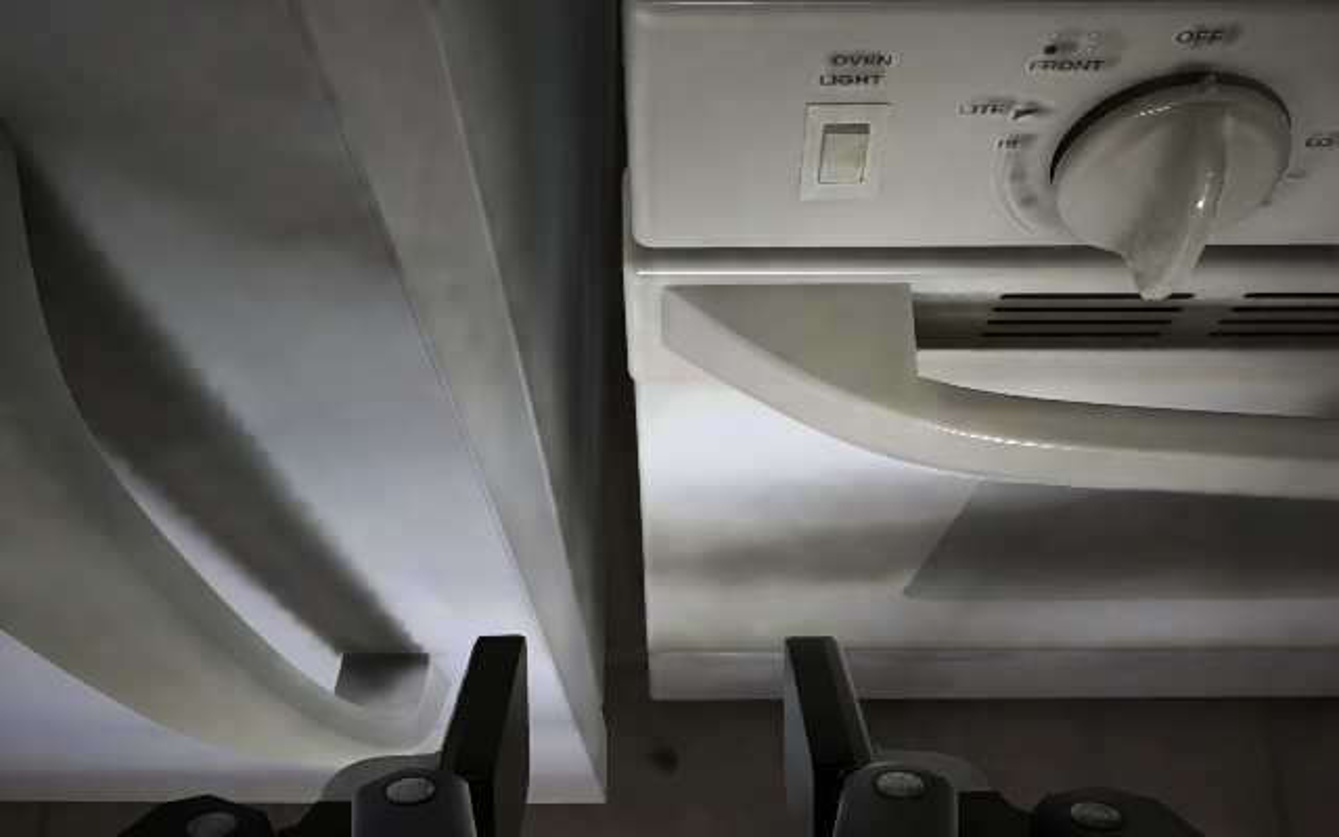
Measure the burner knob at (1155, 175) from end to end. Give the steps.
True size: about 5.0 cm
Edges: (1088, 243), (1252, 79)
Apparent size = sqrt((1252 - 1088)^2 + (243 - 79)^2) = 232 px
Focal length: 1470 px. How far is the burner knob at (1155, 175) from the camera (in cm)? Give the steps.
Depth = focal length * true size / apparent size = 1470 * 5.0 / 232 = 31.7 cm
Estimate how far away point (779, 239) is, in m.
0.348
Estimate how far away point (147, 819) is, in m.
0.143
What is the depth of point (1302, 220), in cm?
34.4
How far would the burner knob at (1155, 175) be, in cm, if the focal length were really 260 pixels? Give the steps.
Depth = focal length * true size / apparent size = 260 * 5.0 / 232 = 5.6 cm
